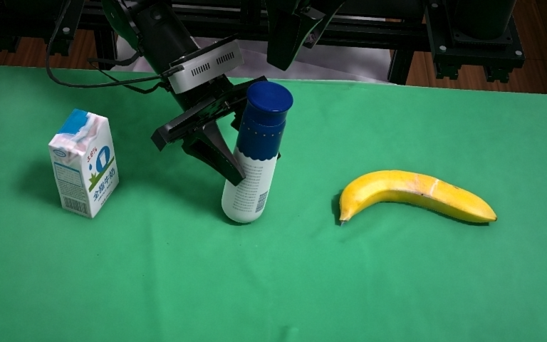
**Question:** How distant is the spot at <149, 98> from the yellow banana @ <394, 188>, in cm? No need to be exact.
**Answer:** 34 centimeters.

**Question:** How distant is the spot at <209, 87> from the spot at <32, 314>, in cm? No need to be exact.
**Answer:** 30 centimeters.

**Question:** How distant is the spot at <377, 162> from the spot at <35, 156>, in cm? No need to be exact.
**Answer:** 42 centimeters.

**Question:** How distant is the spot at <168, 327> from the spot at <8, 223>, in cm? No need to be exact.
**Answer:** 23 centimeters.

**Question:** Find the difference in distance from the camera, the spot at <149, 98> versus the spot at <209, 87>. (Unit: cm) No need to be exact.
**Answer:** 19 centimeters.

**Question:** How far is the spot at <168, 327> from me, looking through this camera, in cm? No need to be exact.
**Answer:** 79 centimeters.

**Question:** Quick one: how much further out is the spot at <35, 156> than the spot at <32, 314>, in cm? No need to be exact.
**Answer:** 14 centimeters.

